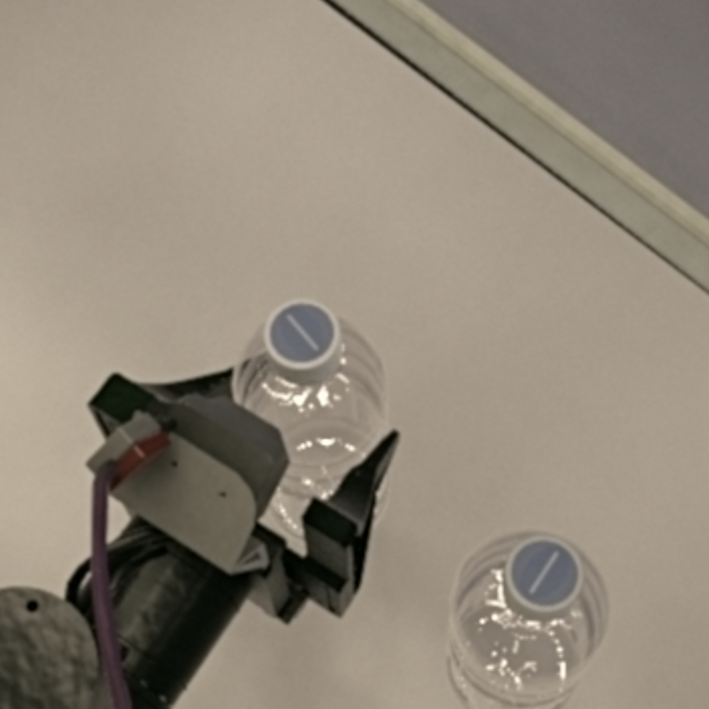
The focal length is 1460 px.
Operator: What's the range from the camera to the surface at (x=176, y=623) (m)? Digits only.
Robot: 0.553
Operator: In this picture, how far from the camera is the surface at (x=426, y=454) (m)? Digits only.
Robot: 0.783
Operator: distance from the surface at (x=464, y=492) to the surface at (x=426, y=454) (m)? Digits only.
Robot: 0.029
